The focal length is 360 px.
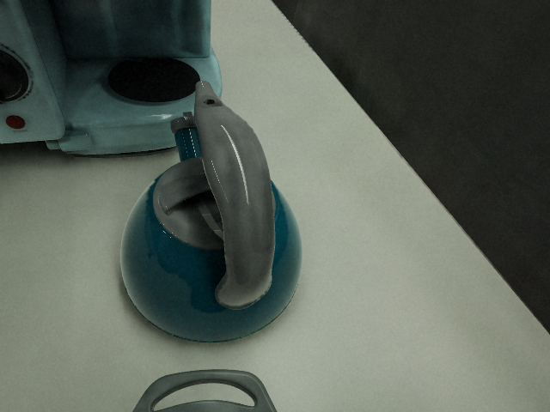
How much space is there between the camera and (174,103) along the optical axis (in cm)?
31.7

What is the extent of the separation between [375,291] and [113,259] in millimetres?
194

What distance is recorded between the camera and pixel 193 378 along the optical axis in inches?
5.45

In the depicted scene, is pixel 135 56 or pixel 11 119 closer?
pixel 11 119

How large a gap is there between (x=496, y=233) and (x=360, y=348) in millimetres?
679

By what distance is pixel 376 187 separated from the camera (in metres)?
0.352

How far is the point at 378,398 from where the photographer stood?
226 millimetres

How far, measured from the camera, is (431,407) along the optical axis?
227 mm

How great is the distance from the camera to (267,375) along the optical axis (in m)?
0.224

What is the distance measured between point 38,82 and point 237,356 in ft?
0.738

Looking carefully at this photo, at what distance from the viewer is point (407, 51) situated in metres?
0.857

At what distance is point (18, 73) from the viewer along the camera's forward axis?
23.2 centimetres

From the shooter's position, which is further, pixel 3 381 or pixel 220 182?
pixel 3 381

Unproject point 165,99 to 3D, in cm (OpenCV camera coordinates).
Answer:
(-9.6, -9.3, 31.8)

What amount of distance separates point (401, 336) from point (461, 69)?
0.708m

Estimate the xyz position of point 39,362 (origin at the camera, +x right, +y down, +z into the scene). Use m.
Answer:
(-0.136, 0.091, 0.209)

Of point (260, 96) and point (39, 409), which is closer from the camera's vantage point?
point (39, 409)
